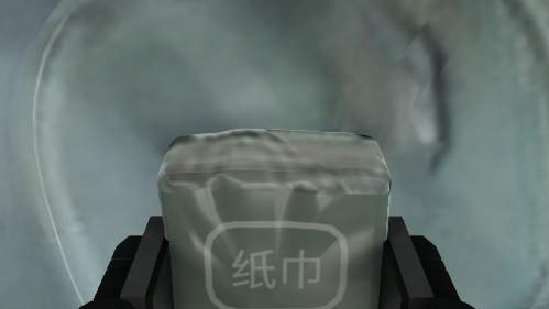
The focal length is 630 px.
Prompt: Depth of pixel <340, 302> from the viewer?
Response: 152 millimeters

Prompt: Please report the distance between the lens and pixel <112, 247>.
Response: 204 millimeters

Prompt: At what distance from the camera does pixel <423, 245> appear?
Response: 152 millimeters

